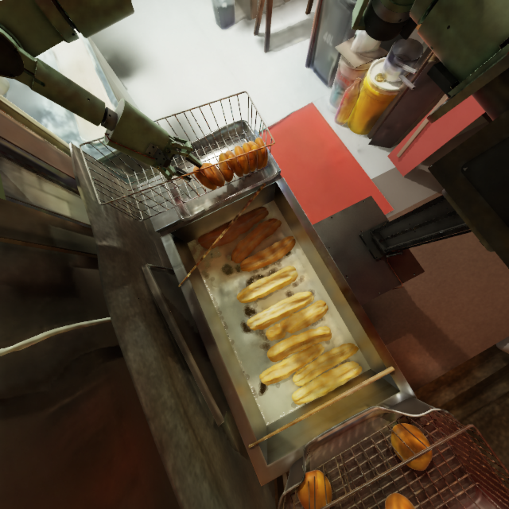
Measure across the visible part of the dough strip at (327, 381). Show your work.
Actual size ≈ 28.0 cm
Opposite edges: (293, 401), (358, 364)
Size in the image = √((358 − 293)² + (401 − 364)²) = 75 px
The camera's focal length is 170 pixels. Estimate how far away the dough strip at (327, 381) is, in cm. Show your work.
Depth = focal length × actual size ÷ size in the image = 170 × 28.0 ÷ 75 = 63.5 cm
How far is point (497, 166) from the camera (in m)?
0.282
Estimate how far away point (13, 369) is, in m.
0.310
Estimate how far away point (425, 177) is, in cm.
145.0
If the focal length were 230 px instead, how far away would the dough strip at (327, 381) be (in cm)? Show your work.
Depth = focal length × actual size ÷ size in the image = 230 × 28.0 ÷ 75 = 85.9 cm
